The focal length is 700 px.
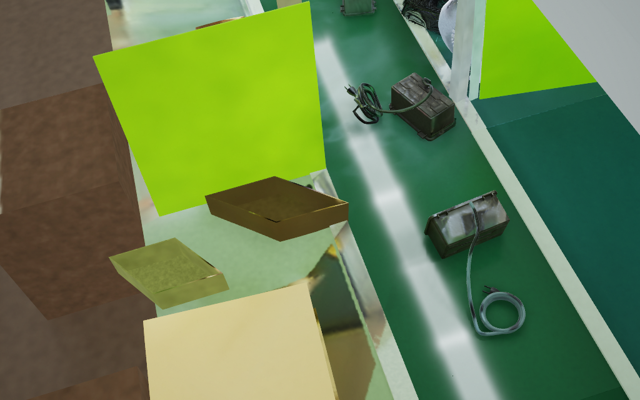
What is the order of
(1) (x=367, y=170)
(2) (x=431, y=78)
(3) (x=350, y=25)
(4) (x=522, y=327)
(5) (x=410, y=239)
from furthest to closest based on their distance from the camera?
(3) (x=350, y=25), (2) (x=431, y=78), (1) (x=367, y=170), (5) (x=410, y=239), (4) (x=522, y=327)

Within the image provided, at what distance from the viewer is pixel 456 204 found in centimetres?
173.1

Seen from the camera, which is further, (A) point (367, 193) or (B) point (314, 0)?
(B) point (314, 0)

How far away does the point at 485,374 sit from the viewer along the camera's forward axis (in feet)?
4.80

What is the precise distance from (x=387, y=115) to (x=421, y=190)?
0.27 m

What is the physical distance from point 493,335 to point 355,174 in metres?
0.55

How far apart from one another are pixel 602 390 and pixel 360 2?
1.32 metres

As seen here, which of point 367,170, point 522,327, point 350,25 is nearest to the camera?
point 522,327

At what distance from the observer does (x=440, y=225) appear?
1.58 m

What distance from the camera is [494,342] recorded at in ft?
4.93

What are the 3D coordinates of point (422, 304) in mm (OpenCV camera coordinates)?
(230, 235, 1573)

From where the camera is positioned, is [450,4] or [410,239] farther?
[450,4]

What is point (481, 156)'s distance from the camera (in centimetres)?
181.5

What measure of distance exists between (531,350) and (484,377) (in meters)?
0.12

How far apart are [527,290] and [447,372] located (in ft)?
0.89

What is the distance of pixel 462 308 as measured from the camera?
1.56 metres

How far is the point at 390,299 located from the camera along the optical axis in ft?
5.21

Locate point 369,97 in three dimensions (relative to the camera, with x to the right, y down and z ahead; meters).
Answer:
(0.140, -0.290, 1.981)

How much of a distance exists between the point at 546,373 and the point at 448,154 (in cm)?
62.2

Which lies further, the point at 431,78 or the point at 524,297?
the point at 431,78

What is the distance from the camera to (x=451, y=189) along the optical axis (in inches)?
69.25

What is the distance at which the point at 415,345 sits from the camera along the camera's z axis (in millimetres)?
1515

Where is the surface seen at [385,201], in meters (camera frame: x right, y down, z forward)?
(0.163, 0.004, 1.755)
